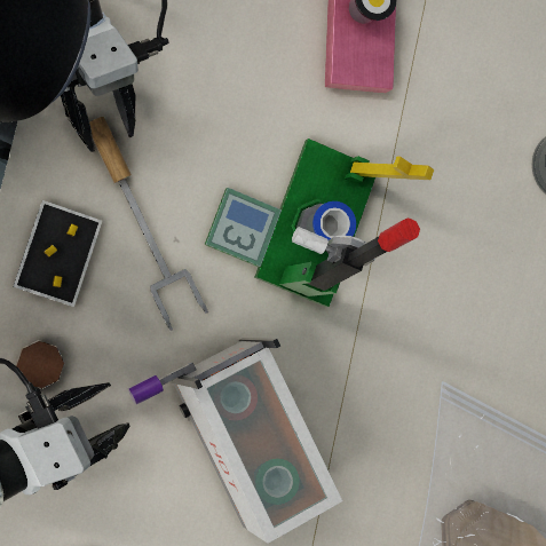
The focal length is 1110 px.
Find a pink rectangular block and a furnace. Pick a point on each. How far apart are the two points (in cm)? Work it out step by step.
Pink rectangular block: pixel (372, 47), depth ≈ 118.5 cm
Furnace: pixel (261, 455), depth ≈ 106.0 cm
Offset across the image ≈ 43.1 cm
Depth offset = 118.5 - 106.0 = 12.5 cm
Straight-line distance = sqrt(offset across the image^2 + depth offset^2) = sqrt(43.1^2 + 12.5^2) = 44.9 cm
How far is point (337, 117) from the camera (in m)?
1.20
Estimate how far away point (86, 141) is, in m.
1.09
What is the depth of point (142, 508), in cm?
112.6
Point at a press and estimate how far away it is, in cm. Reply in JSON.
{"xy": [331, 179], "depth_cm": 117.7}
